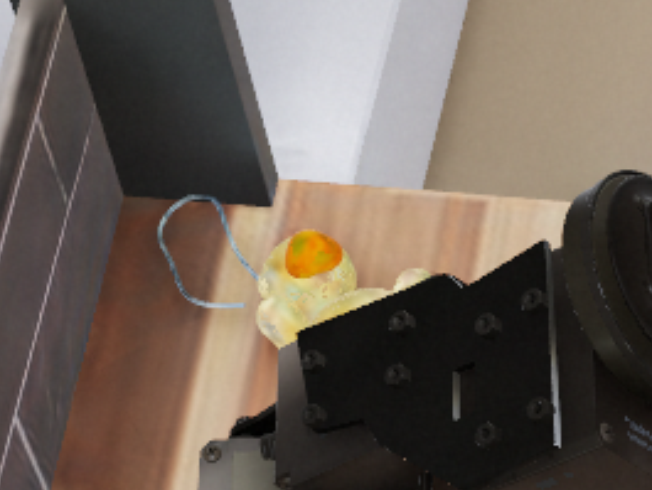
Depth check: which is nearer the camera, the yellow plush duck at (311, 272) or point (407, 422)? point (407, 422)
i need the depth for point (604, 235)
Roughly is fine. approximately 52 cm
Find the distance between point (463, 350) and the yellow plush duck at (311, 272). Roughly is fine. approximately 28 cm
